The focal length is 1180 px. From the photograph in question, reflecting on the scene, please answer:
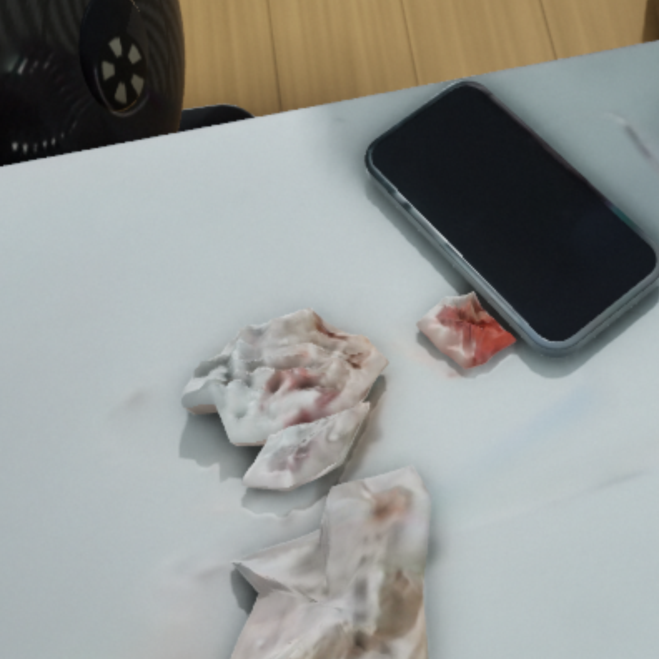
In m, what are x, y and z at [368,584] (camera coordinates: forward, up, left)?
(0.499, -0.107, -0.016)

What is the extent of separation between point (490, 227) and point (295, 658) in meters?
0.220

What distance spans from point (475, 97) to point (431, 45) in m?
1.034

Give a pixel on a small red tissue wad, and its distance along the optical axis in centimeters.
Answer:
[460, 315], 55.2 centimeters

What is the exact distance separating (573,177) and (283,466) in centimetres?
20.0

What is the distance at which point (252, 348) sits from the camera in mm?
546

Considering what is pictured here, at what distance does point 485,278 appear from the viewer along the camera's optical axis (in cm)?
55.7

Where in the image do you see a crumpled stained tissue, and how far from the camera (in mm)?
(302, 413), 532 mm

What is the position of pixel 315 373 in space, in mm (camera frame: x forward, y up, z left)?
(532, -20, 6)

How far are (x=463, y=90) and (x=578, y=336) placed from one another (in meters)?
0.151

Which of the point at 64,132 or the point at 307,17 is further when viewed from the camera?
the point at 307,17

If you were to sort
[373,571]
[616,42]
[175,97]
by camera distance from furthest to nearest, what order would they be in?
[616,42] > [175,97] > [373,571]

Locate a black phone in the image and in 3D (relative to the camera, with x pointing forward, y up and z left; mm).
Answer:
(508, 192), at (575, 68, -88)

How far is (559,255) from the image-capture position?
1.824 ft

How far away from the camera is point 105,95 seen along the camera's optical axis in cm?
114.8

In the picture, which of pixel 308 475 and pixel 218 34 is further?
pixel 218 34

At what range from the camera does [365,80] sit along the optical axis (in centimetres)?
159.1

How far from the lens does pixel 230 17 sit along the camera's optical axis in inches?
65.97

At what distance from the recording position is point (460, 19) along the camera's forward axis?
1609mm

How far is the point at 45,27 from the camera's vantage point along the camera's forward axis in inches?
41.96
